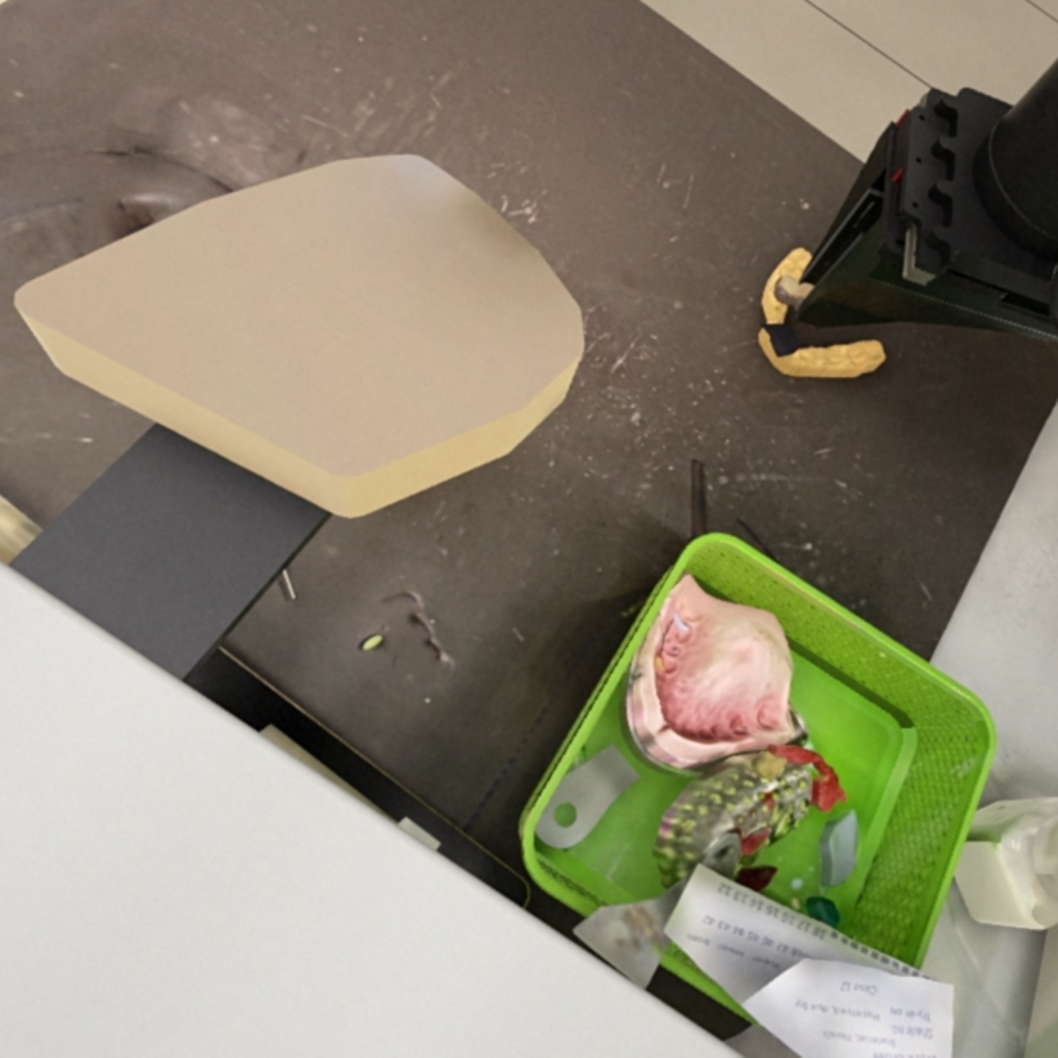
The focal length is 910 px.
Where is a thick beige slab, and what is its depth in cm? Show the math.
Position in the image: (312, 335)
Edge pixels: (147, 417), (536, 249)
Apparent span = sqrt((536 - 147)^2 + (417 - 249)^2) = 424 px
Real span: about 8.8 cm
Depth = focal length * real span / apparent span = 910 * 8.8 / 424 = 18.9 cm
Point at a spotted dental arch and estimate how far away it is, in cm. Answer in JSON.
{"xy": [744, 816], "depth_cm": 30.1}
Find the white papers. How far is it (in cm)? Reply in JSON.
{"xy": [816, 995], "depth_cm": 25.9}
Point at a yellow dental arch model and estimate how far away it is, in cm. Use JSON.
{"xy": [854, 362], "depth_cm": 43.4}
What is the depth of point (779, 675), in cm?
34.9
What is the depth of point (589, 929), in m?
0.251
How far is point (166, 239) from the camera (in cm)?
18.3
